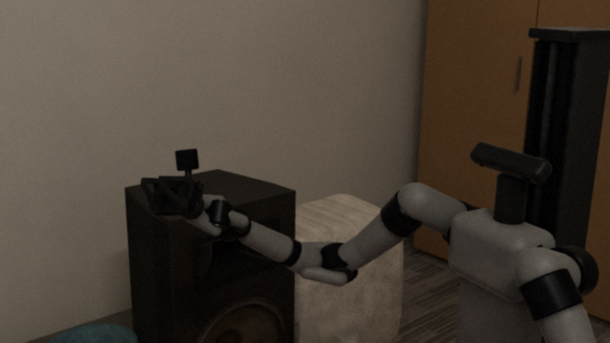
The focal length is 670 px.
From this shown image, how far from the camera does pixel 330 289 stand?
2142mm

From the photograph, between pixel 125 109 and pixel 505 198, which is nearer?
pixel 505 198

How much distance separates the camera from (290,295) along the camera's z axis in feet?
6.69

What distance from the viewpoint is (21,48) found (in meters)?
2.08

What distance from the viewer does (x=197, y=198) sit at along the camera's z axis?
4.272ft

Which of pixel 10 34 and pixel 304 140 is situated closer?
pixel 10 34

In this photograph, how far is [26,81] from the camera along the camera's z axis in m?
2.11

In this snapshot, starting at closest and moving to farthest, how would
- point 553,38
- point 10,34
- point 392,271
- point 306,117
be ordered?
1. point 553,38
2. point 10,34
3. point 392,271
4. point 306,117

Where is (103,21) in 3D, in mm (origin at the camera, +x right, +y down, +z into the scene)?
(-671, -499, 2231)

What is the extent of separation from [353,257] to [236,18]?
4.511 feet

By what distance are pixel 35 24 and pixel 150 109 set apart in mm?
495

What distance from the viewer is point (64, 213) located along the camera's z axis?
2.28 metres

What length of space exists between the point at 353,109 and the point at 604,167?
3.629 ft

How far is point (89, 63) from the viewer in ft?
7.31

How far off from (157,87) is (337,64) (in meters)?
0.90

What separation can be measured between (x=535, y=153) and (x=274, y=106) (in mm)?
1572

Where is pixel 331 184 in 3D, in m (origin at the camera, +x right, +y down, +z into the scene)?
(0.124, 0.061, 3.123)

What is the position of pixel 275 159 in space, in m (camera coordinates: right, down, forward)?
(-0.127, -0.053, 2.859)

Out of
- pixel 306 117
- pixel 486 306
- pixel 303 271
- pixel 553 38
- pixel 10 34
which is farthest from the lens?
pixel 306 117

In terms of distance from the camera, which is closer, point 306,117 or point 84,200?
point 84,200

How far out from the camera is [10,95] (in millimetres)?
2084

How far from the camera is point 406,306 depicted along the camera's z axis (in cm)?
284.0

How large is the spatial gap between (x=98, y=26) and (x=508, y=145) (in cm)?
171.5
